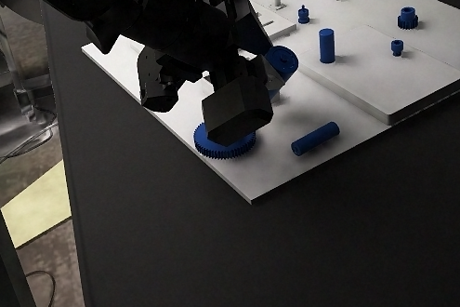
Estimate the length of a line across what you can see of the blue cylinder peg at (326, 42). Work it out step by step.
True span ≈ 4.0 cm
Edge pixels: (326, 27), (327, 64)
Span in pixels = √((327 − 326)² + (64 − 27)²) = 37 px
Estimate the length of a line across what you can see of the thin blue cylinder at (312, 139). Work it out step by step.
True span ≈ 5.2 cm
Edge pixels: (292, 151), (338, 126)
Span in pixels = √((338 − 292)² + (151 − 126)²) = 52 px
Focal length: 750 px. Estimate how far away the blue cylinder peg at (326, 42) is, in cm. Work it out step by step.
Depth = focal length × true span ÷ span in pixels = 750 × 4.0 ÷ 37 = 81.1 cm
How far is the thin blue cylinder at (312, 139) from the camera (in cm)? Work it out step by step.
Depth = focal length × true span ÷ span in pixels = 750 × 5.2 ÷ 52 = 75.0 cm
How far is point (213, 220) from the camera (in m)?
0.684
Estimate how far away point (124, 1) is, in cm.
61.0
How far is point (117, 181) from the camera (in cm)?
75.6
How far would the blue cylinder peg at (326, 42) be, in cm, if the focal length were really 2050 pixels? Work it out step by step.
Depth = focal length × true span ÷ span in pixels = 2050 × 4.0 ÷ 37 = 221.6 cm
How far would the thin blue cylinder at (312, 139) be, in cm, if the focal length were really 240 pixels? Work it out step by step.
Depth = focal length × true span ÷ span in pixels = 240 × 5.2 ÷ 52 = 24.0 cm
